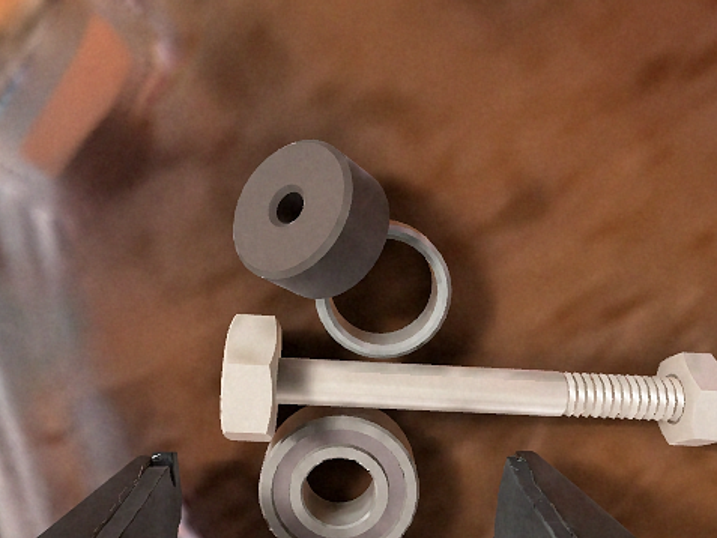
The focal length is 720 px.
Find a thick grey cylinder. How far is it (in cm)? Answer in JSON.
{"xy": [328, 224], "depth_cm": 7.9}
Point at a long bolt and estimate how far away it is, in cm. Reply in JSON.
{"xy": [678, 398], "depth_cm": 9.4}
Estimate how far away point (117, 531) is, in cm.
7.2
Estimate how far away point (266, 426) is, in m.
0.09
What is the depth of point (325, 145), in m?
0.08
